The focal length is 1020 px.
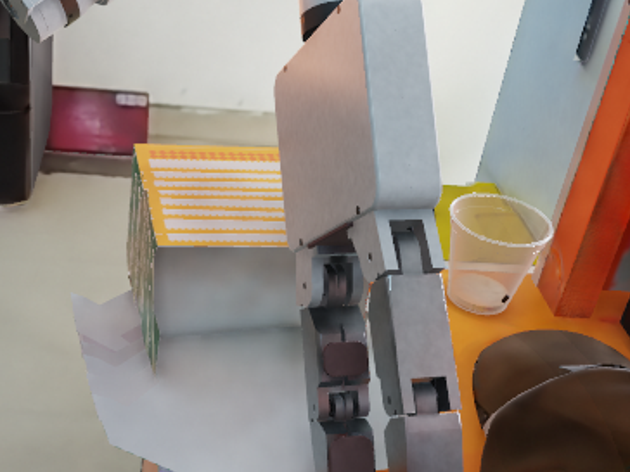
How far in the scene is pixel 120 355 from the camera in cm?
82.6

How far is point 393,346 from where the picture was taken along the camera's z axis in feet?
1.80

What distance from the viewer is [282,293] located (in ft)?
2.87

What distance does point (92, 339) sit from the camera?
0.84 metres

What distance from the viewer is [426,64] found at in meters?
0.58

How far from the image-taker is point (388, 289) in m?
0.56

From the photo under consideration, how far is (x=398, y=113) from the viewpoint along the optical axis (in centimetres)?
57.2

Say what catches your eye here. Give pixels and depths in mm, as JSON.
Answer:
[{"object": "clear plastic cup", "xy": [501, 230], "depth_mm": 998}, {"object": "striped box", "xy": [210, 216], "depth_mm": 808}]

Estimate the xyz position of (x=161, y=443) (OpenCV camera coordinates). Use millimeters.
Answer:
(-114, 155, 744)

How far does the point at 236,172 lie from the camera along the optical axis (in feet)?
2.88
